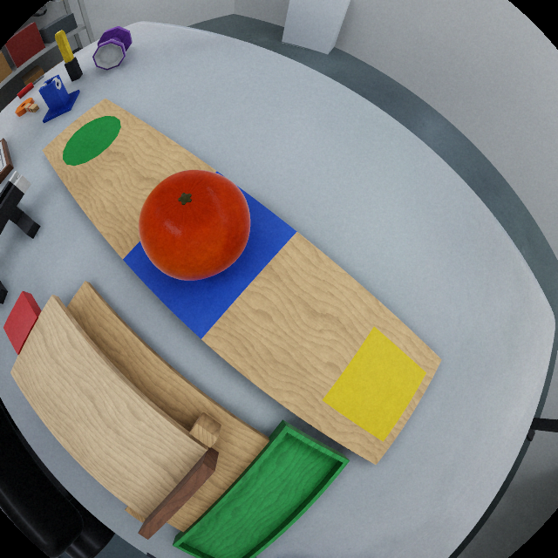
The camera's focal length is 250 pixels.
Checking: how far is point (193, 364) from the tilted wooden board located at (59, 358)? Tell me briefly.

Somewhere around 101 mm.

Checking: how far is the long board located at (108, 170) from point (299, 321)? Tell me briefly.

Somewhere around 227 mm.

Checking: how far is point (418, 503) from point (506, 406)? Tell me briefly.

Somewhere around 168 mm.

Checking: how far is point (135, 256) from point (206, 527)? Tell me briefly.

Somewhere around 232 mm.

What is the depth value of the long board located at (108, 170)? Answer in a sentence.

The camera is 187 mm from the long board located at (108, 170).

Tell me how far into the scene point (135, 256) sits, measured from the camera. Tell me briefly.

Looks like 172 mm.

What's the distance from my viewpoint to the tilted wooden board located at (59, 358)? Answer in a sentence.

The depth is 117 mm.

